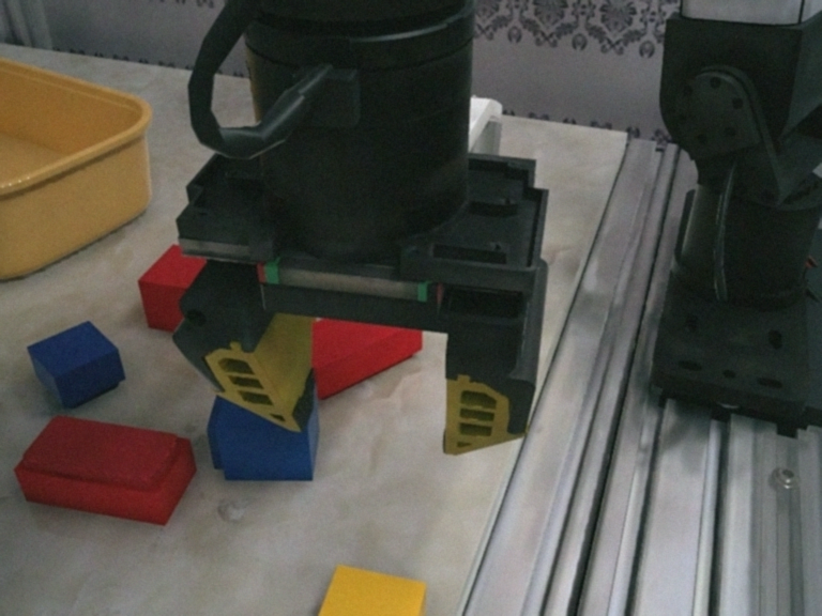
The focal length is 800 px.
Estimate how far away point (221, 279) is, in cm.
23.6
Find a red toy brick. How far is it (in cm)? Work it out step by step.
Pixel: (150, 493)
Opposite edges: (23, 453), (189, 483)
Apparent span = √((189 - 23)² + (483 - 453)²) = 169 px
Physical span ≈ 6.7 cm
Depth = focal length × physical span / apparent span = 800 × 6.7 / 169 = 31.7 cm
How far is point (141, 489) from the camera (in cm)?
32.0
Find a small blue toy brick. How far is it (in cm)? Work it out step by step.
Pixel: (70, 378)
Opposite edges: (40, 381), (118, 348)
Apparent span = √((118 - 40)² + (381 - 348)²) = 85 px
Physical span ≈ 4.3 cm
Depth = focal length × physical span / apparent span = 800 × 4.3 / 85 = 40.5 cm
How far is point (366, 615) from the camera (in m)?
0.261
